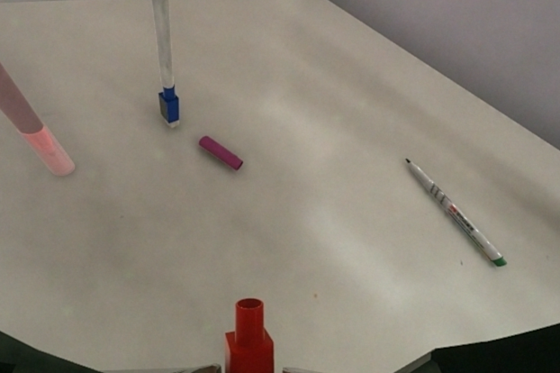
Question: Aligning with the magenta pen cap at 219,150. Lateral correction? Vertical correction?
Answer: Left by 3.3 centimetres / up by 7.5 centimetres

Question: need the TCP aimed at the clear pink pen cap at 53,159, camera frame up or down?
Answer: Up

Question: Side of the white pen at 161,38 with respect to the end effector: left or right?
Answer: Left

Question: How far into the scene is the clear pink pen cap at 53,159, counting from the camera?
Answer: 14.1 centimetres

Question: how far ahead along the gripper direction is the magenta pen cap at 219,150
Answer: 12.9 centimetres

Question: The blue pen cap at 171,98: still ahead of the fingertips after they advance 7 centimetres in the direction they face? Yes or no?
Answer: Yes

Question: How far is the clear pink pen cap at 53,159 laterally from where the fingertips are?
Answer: Left by 13.0 centimetres

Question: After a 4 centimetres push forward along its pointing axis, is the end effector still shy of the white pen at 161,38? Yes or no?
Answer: Yes

